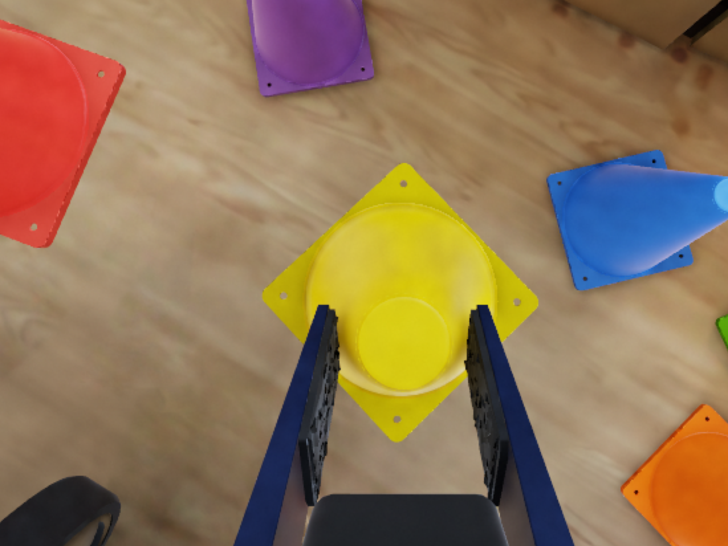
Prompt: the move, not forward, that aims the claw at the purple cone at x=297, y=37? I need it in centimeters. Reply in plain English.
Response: 10.1 centimetres to the left and 7.0 centimetres up to line up with the purple cone at x=297, y=37.

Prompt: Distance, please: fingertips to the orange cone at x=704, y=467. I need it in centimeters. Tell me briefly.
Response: Looks like 43.9 centimetres.

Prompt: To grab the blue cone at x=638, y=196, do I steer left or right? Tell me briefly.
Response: Pretty sure it's right.

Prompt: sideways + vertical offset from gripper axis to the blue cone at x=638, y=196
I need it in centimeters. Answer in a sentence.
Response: Move the gripper 20.1 centimetres to the right and 4.8 centimetres down.

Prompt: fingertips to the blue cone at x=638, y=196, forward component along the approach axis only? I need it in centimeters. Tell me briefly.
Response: The blue cone at x=638, y=196: 23.7 centimetres.

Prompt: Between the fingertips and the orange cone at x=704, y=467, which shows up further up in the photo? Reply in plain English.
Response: In the photo, the fingertips appear further up.

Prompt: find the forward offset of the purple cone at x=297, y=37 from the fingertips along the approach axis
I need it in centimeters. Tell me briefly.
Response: Still 35.2 centimetres.

